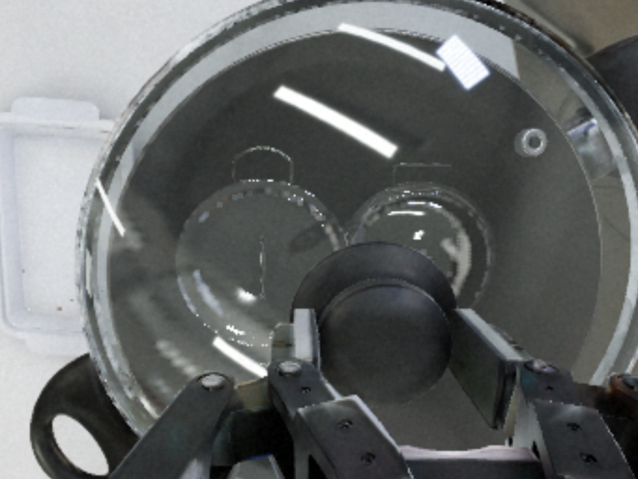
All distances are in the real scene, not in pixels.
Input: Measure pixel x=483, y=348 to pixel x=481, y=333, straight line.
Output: 0.2 inches
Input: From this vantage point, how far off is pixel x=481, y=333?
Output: 5.6 inches
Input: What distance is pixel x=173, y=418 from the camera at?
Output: 3.7 inches
